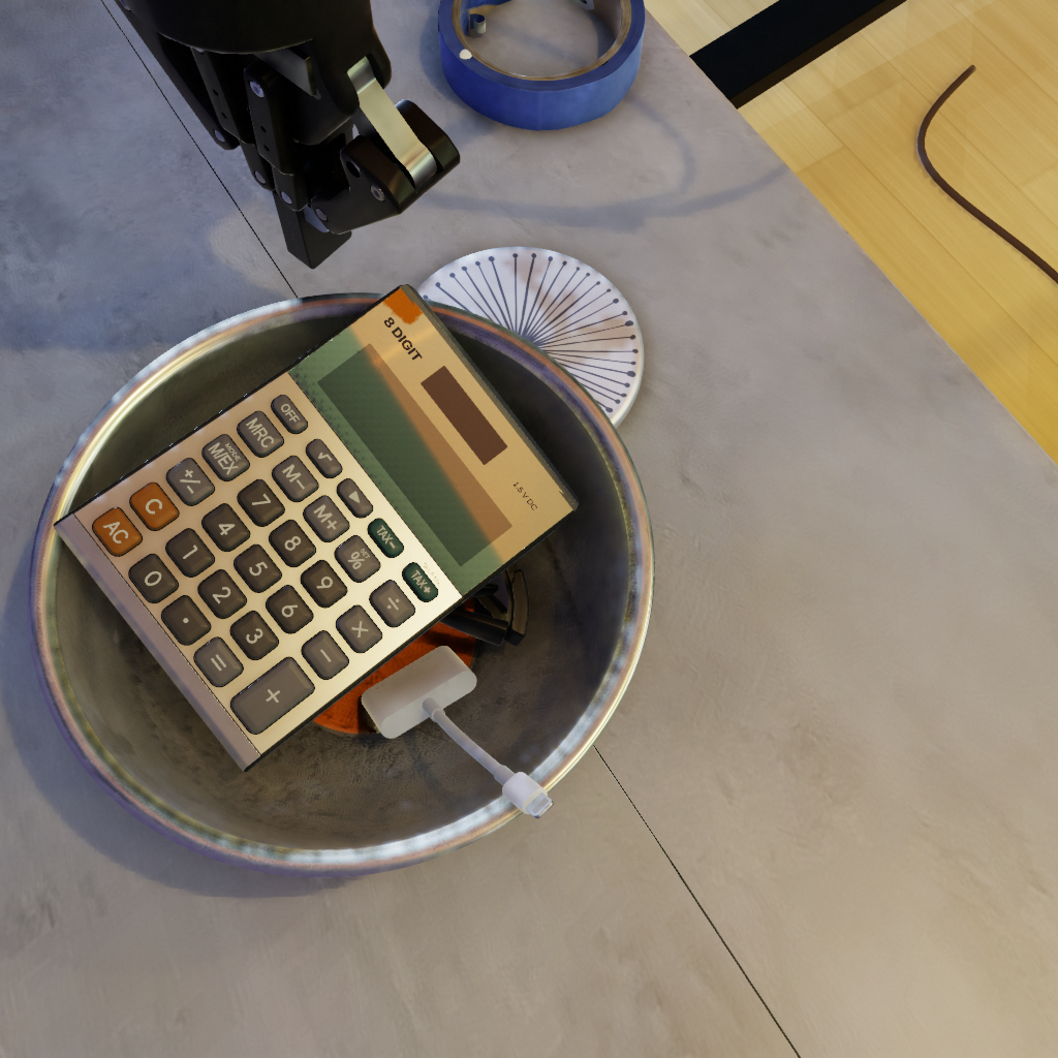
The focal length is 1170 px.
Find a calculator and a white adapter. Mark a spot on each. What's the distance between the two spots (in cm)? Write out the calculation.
Calculator: pixel (331, 549), depth ≈ 39.1 cm
White adapter: pixel (398, 698), depth ≈ 41.0 cm
Gap across the image ≈ 5.6 cm
Depth gap = 41.0 − 39.1 = 1.9 cm
Total distance = √(gap across the image² + depth gap²) = √(5.6² + 1.9²) = 5.9 cm
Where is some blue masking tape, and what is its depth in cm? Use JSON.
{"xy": [601, 80], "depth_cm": 52.0}
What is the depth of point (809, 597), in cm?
45.0
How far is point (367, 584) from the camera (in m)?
0.391
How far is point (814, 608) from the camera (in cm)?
44.8
